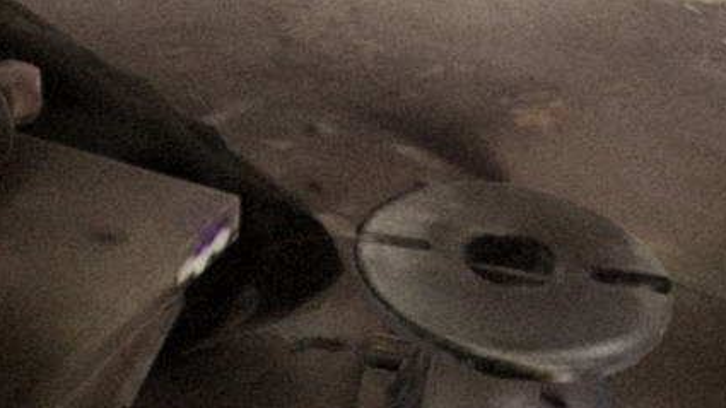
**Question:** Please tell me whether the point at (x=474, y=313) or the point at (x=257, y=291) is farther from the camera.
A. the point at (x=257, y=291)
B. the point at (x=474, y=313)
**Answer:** A

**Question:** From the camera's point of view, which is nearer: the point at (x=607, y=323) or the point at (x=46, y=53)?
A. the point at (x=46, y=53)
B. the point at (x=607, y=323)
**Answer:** B

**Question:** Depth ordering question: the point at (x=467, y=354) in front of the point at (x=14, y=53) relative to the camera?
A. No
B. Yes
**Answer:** B

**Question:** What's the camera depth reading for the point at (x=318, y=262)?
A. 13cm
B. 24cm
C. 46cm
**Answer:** C

